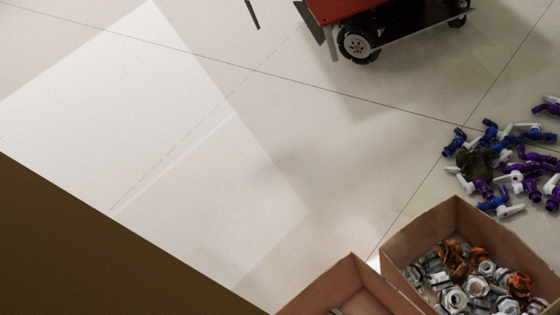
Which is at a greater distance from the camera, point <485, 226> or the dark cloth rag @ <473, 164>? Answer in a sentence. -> In terms of distance to the camera, between point <485, 226> and the dark cloth rag @ <473, 164> the larger belongs to the dark cloth rag @ <473, 164>.
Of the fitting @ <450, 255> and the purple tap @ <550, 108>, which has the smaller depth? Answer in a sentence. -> In the comparison between the fitting @ <450, 255> and the purple tap @ <550, 108>, the closer to the camera is the fitting.
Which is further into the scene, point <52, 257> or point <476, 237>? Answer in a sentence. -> Given point <52, 257> and point <476, 237>, the farther one from the lens is point <476, 237>.
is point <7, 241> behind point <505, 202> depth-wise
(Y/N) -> N
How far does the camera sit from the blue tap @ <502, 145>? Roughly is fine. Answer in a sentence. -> The distance between the camera and the blue tap @ <502, 145> comes out to 130 cm.
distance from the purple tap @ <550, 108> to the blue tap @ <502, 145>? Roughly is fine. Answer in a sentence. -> The straight-line distance between the purple tap @ <550, 108> and the blue tap @ <502, 145> is 17 cm.
